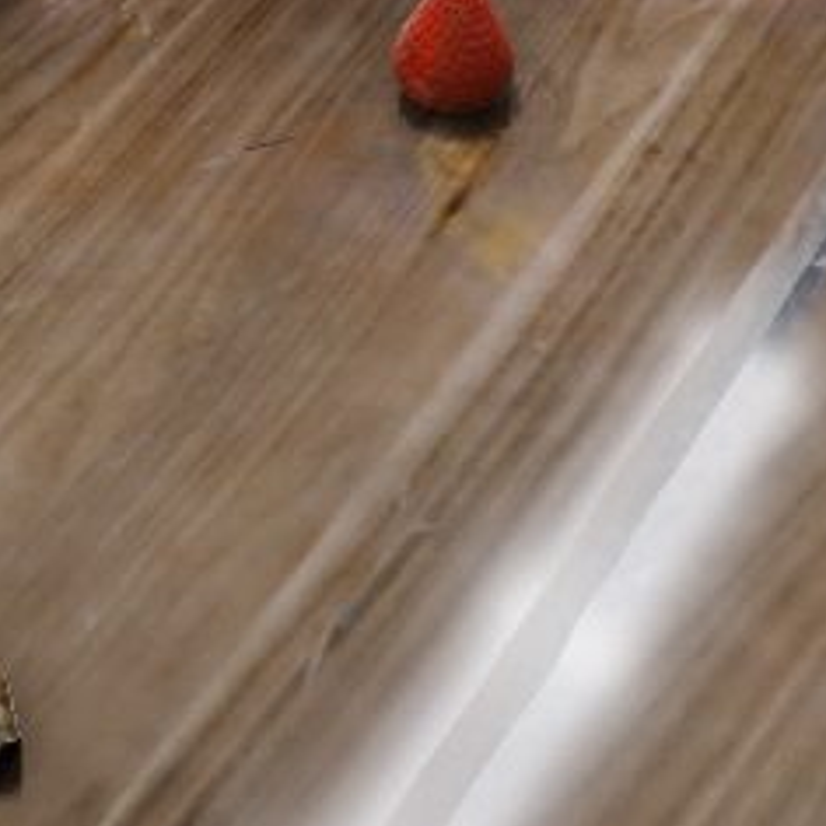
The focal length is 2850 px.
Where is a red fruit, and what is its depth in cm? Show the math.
Location: (463, 57)
Edges: (415, 10), (500, 96)
Size in pixels = √((500 − 415)² + (96 − 10)²) = 121 px
Real size ≈ 4.4 cm
Distance = focal length × real size ÷ size in pixels = 2850 × 4.4 ÷ 121 = 103.6 cm
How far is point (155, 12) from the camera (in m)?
1.071
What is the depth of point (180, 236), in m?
0.990
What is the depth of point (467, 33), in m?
1.016
